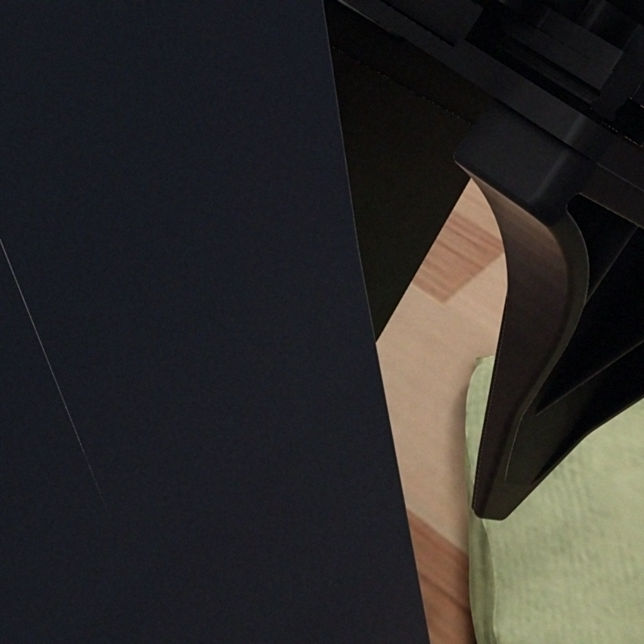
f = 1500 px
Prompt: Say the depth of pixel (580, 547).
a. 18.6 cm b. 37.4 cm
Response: b. 37.4 cm

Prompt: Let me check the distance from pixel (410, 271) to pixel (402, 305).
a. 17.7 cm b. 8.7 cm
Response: b. 8.7 cm

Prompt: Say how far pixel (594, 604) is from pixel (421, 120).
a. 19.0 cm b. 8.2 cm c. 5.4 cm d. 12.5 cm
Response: d. 12.5 cm

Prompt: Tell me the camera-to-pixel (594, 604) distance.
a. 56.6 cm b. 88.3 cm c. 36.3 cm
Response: c. 36.3 cm

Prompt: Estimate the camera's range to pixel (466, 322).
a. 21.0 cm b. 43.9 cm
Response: b. 43.9 cm

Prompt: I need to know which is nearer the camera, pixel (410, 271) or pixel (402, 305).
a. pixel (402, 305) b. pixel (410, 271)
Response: b. pixel (410, 271)

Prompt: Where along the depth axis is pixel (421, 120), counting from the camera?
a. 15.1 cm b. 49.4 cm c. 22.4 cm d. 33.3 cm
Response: d. 33.3 cm

